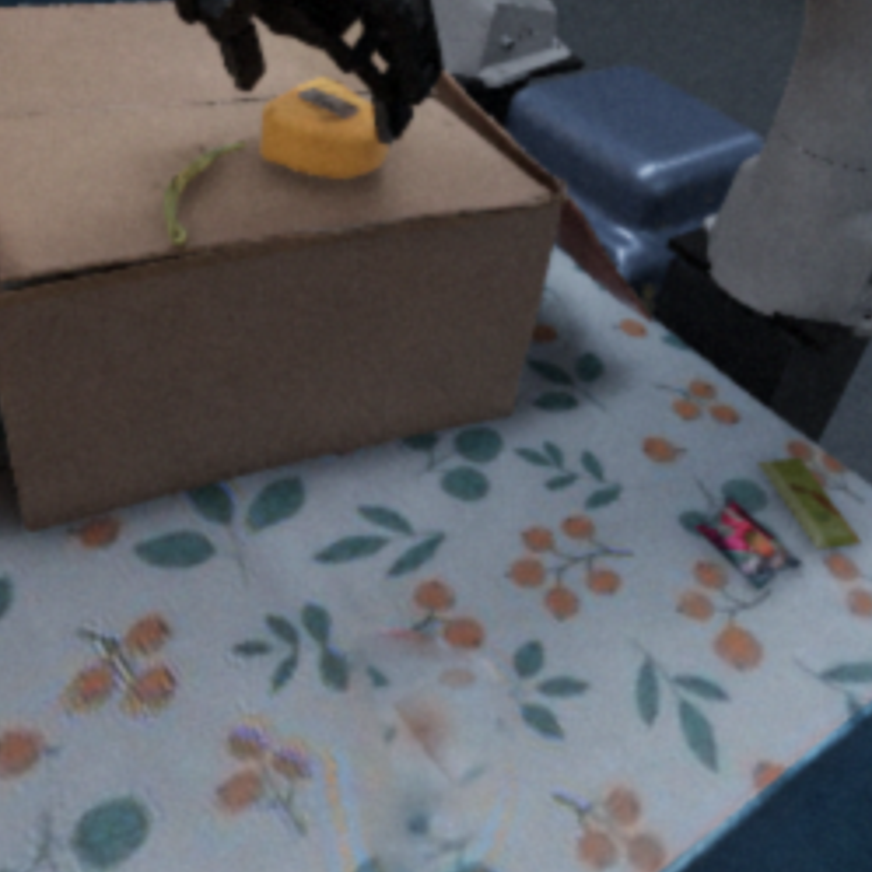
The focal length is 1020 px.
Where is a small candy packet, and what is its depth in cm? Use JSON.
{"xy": [733, 544], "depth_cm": 64.1}
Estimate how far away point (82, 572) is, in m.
0.565
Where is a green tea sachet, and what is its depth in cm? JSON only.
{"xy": [779, 471], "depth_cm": 70.3}
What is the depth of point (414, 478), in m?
0.659
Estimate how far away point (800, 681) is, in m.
0.577
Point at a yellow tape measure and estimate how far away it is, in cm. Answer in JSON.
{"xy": [323, 134], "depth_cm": 56.6}
